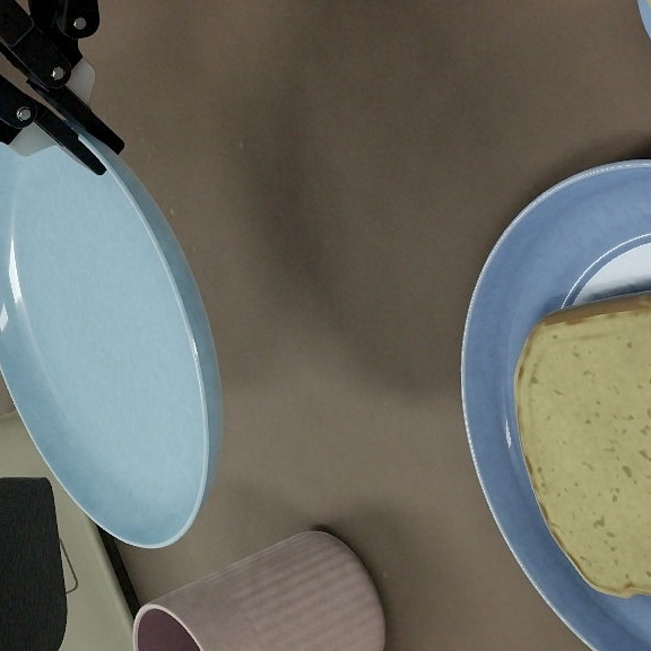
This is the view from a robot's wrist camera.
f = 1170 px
(1) Break down the path from the hand to the spot at (524, 101) into its three gripper-frame parts. [cm] Just the number. Use signs: + is right and up and forward.
Solution: (3.0, 0.7, 30.6)
(2) How far does the TCP still need to travel forward to reach the level of the light blue plate at pixel (103, 280), in cm? Just the number.
Solution: 32.4
(3) What direction, left or right, puts the gripper in line with the bread at pixel (649, 379)?
Solution: right
(4) Tell me whether the light blue plate at pixel (103, 280) is left or right of the end effector.
Solution: left
(5) Lateral shift needed to align the end effector with the spot at (294, 94), in cm? Just the number. Positive means right.
Solution: -7.0
(6) Teleop check — nudging the hand 10 centimeters forward, would it still be short of the bread at pixel (649, 379)? Write 1 for yes and 0 for no.
Solution: 1
